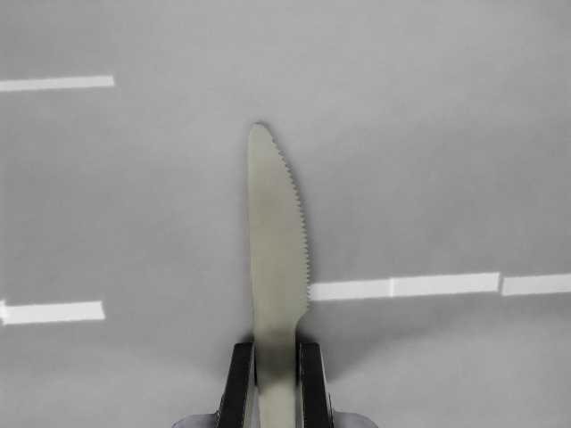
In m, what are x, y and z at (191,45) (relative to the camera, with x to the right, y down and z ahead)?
(-0.024, -0.043, 0.096)

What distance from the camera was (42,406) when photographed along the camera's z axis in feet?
0.442

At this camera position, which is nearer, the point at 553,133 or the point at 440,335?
the point at 553,133

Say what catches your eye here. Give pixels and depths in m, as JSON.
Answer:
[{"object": "pale plastic knife", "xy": [268, 250], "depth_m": 0.112}]

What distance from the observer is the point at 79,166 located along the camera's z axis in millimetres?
106

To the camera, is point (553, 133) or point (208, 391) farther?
point (208, 391)

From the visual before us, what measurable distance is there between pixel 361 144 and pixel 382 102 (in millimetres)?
12

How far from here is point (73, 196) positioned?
0.358ft

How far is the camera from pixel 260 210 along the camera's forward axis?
108 millimetres

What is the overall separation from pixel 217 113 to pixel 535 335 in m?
0.125

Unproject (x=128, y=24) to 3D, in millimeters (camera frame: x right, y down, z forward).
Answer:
(-39, -48, 94)

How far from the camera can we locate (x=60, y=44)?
3.77 inches

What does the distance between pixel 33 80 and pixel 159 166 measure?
0.038 m

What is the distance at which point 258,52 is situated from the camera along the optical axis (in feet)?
0.316

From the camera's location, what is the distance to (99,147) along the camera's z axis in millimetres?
104

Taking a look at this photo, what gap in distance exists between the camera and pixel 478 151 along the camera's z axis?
10.5cm

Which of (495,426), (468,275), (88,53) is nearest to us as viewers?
(88,53)

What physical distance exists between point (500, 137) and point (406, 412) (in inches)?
3.94
